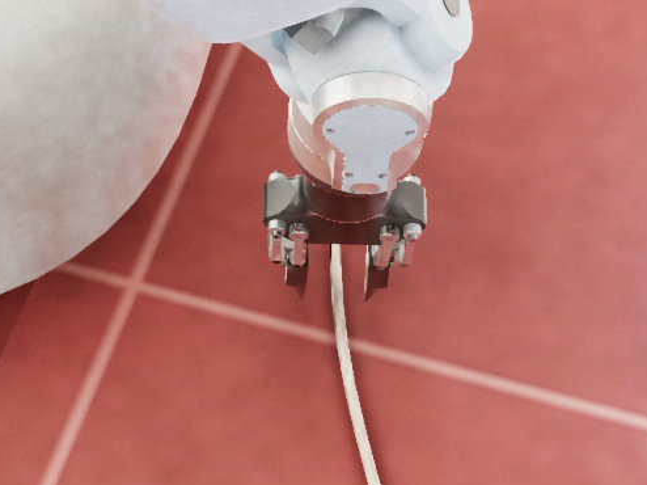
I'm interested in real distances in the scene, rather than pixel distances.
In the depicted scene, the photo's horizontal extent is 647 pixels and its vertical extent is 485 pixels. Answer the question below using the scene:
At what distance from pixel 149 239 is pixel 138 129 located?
0.442ft

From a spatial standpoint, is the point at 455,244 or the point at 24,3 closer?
the point at 24,3

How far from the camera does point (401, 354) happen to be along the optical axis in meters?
1.55

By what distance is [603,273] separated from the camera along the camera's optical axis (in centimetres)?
159.8

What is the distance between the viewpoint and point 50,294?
5.134 feet

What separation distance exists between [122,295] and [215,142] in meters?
0.14

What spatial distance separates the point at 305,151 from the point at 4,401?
0.906 feet

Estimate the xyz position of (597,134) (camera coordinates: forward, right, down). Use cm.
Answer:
(166.7, 17.9, -7.0)

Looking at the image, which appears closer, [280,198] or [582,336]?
[280,198]

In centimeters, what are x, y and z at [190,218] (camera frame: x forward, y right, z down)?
(160.7, -8.3, -1.5)

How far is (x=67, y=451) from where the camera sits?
149.6 cm

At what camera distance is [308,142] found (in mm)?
1347

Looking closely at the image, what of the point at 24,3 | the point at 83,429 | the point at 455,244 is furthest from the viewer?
the point at 455,244

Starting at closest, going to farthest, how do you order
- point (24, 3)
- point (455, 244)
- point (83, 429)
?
point (24, 3)
point (83, 429)
point (455, 244)

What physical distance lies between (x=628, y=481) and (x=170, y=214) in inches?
13.11

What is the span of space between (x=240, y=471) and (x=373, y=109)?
32.2cm

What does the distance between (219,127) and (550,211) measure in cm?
22.0

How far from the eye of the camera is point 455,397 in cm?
153.4

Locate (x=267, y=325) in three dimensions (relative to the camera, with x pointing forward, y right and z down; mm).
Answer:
(1559, -34, 51)

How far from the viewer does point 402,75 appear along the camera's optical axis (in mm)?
1257

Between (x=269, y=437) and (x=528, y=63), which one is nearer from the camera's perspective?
(x=269, y=437)

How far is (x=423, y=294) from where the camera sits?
5.184 ft

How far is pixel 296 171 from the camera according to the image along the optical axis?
163.5cm
